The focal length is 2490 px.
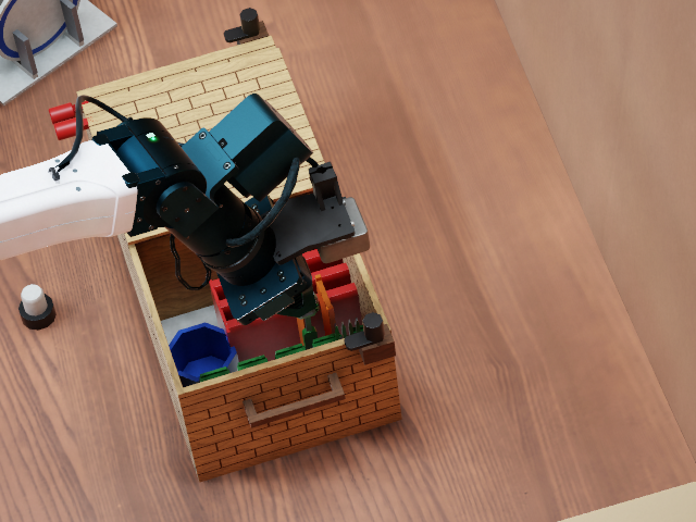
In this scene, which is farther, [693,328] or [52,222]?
[693,328]

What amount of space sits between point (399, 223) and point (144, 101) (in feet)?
0.89

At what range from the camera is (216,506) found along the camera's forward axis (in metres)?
2.17

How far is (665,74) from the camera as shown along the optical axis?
77.87 inches

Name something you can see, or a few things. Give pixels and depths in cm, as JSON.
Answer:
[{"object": "cylinder", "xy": [39, 308], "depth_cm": 228.9}, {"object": "dish drainer", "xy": [20, 81], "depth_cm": 249.0}]

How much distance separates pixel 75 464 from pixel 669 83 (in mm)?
638

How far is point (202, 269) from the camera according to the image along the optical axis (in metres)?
2.25

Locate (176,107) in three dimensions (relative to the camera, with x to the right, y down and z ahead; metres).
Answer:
(-0.155, -0.139, 2.252)

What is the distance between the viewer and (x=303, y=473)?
218.2cm

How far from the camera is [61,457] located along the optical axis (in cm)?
221.5

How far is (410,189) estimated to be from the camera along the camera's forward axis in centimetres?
236.9

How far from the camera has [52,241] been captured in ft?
6.13

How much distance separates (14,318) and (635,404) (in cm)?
58.1

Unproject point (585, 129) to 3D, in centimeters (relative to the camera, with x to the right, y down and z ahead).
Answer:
(21.6, -11.9, 226.3)

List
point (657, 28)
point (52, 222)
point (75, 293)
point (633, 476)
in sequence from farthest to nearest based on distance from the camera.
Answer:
point (75, 293) → point (633, 476) → point (657, 28) → point (52, 222)

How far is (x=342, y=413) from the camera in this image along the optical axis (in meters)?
2.17

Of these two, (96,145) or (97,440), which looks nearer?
(96,145)

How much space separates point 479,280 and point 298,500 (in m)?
0.28
